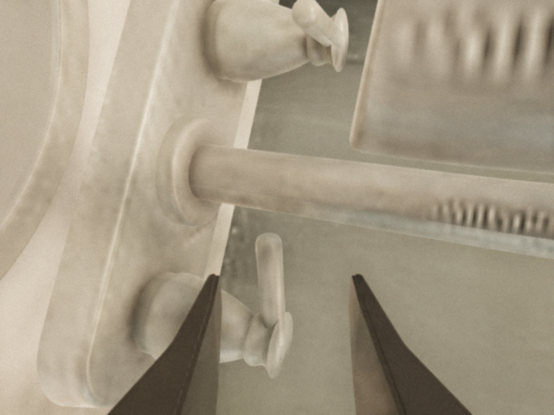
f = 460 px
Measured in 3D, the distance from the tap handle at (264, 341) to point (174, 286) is 0.032 m.
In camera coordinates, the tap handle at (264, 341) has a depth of 0.130 m.
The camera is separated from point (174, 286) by 0.141 m.
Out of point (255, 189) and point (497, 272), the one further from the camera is point (497, 272).
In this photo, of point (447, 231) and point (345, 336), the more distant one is point (345, 336).
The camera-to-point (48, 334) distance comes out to 0.126 m.
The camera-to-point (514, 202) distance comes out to 0.111 m.
